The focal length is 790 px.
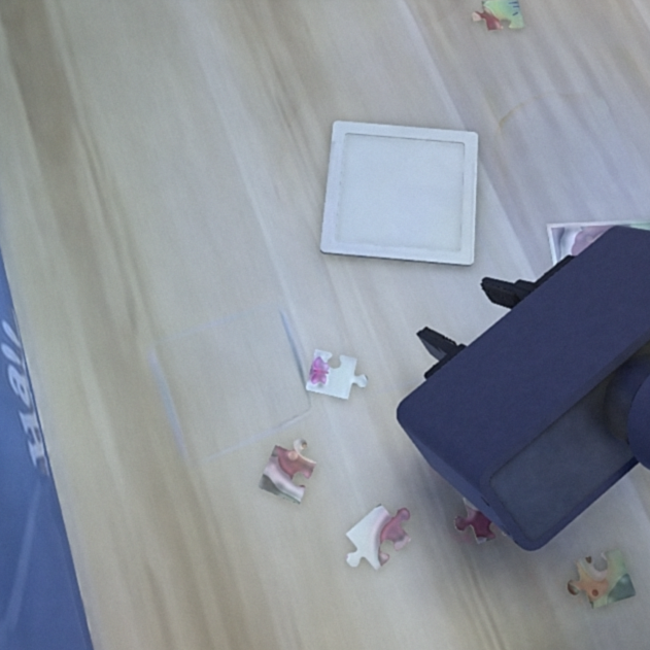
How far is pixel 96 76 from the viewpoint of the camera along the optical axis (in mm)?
622

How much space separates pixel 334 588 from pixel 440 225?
0.262 metres

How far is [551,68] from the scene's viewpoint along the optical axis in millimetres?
626

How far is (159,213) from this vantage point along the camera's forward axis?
0.583 metres

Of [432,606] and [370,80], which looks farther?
[370,80]

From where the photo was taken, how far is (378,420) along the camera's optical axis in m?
0.533

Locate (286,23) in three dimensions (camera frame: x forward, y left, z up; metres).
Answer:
(0.639, 0.031, 0.243)

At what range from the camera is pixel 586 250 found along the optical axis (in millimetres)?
387

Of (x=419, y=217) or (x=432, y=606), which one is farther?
(x=419, y=217)

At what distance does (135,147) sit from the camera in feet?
1.971

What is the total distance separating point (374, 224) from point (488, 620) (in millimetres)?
278

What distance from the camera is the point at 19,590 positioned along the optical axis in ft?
1.342

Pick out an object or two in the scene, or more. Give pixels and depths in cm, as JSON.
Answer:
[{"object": "white puzzle board", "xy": [382, 168], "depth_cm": 59.3}]

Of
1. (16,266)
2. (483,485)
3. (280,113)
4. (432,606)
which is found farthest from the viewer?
(280,113)

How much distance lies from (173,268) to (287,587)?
23.3 cm

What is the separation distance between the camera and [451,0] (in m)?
0.648

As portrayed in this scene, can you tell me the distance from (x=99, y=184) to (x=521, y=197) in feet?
1.028

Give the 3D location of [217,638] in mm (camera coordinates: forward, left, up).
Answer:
(487, 66, -192)
